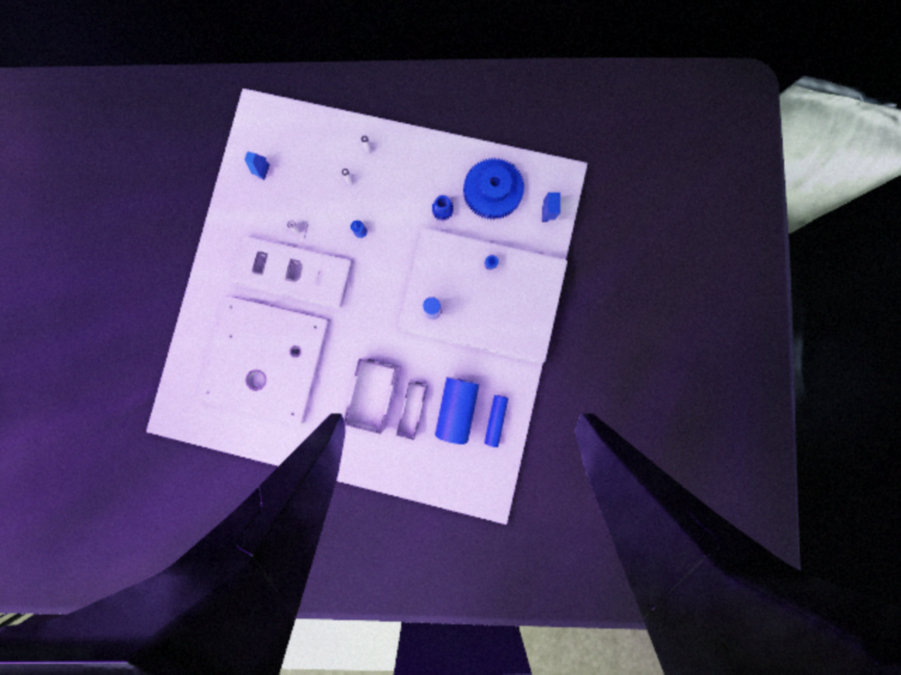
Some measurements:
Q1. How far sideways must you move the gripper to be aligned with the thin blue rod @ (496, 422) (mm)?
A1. Right by 49 mm

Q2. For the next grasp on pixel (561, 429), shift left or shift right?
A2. Right

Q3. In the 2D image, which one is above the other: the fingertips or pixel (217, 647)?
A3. The fingertips

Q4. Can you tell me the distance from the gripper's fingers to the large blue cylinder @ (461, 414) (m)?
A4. 0.180 m

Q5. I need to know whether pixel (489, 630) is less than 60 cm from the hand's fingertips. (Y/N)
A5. Y

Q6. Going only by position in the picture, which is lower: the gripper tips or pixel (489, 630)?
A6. Pixel (489, 630)

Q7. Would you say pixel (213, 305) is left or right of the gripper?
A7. Left

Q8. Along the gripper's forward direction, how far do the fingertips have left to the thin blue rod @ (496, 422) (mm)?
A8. 132 mm

